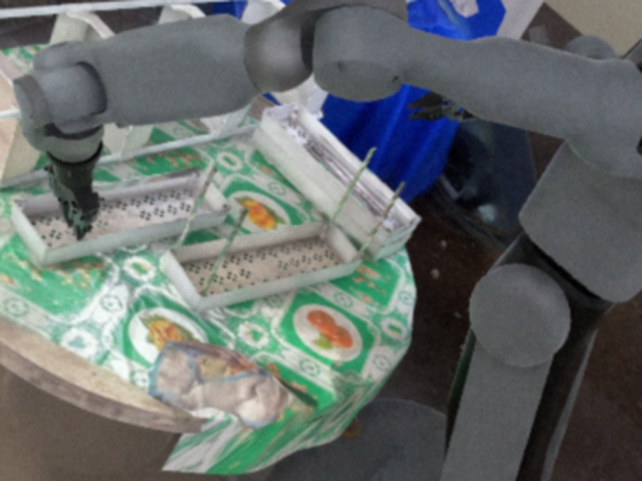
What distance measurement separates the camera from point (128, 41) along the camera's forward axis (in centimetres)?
100.5

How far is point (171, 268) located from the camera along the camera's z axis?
1430 mm

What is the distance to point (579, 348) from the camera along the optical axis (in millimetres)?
1390

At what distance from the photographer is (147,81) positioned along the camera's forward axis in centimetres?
101.1

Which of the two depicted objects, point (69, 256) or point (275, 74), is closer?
point (275, 74)

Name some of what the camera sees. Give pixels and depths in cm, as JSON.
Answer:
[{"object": "patterned rag", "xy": [263, 396], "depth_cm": 133.0}, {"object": "tray", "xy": [297, 156], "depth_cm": 172.3}]

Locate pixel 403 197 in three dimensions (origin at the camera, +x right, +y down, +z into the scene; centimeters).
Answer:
(23.5, -12.3, 271.2)

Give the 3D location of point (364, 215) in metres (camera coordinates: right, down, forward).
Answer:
(0.076, -0.043, 1.660)

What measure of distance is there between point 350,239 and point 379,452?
1.281 ft

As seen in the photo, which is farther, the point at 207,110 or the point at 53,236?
the point at 53,236

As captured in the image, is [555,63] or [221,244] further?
[221,244]

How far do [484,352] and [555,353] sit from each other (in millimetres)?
102

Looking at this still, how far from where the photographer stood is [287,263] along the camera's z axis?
1.57 metres

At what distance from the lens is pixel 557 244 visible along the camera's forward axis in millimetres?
1286

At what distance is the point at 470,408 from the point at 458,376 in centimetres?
6.3

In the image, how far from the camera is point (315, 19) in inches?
36.84

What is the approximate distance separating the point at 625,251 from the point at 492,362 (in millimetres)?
269

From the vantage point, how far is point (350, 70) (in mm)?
896
